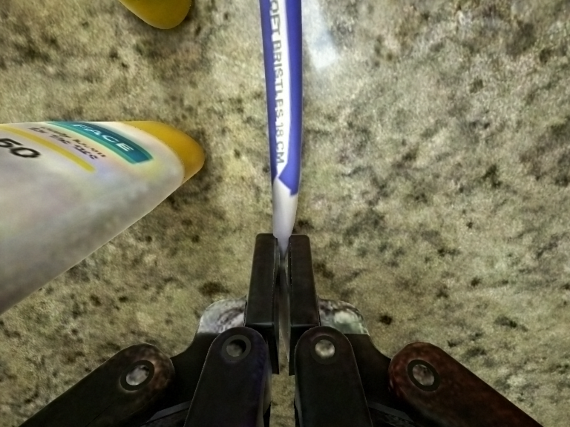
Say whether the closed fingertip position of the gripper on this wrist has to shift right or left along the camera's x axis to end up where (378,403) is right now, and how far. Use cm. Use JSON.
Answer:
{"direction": "right", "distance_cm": 1.8}

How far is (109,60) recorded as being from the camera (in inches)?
5.14

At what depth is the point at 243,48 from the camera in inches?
4.97

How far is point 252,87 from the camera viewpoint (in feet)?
0.43

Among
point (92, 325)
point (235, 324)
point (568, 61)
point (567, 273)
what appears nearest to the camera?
point (235, 324)

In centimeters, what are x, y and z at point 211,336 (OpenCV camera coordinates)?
(-1.7, 2.8, 7.2)

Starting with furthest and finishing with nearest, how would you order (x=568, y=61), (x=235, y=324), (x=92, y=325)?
(x=92, y=325), (x=568, y=61), (x=235, y=324)

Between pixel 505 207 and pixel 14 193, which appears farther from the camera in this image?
pixel 505 207

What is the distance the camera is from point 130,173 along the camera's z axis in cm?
7.9

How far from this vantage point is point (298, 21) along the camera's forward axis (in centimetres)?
7.8

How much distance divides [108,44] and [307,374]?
0.14m

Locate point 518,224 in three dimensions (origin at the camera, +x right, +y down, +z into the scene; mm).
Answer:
(108, 5, 143)

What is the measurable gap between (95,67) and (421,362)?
0.16 meters

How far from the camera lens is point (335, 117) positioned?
13.3 cm

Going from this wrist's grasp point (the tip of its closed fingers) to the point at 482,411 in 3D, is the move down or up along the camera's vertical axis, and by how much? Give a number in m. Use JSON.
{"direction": "down", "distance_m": 0.020}

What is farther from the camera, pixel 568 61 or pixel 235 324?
pixel 568 61

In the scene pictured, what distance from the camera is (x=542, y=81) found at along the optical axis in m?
0.12

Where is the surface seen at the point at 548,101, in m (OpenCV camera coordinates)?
(0.107, -0.045, 0.126)

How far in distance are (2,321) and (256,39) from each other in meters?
0.21

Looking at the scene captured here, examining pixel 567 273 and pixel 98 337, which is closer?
pixel 567 273

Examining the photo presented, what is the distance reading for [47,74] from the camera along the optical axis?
0.439 ft

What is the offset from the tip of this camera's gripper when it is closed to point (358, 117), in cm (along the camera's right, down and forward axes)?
(3.2, -5.5, 2.4)

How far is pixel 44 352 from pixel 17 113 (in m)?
0.14

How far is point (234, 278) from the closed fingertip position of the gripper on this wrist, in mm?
62

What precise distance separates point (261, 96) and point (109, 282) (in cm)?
12.6

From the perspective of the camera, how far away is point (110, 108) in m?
0.14

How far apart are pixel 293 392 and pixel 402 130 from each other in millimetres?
157
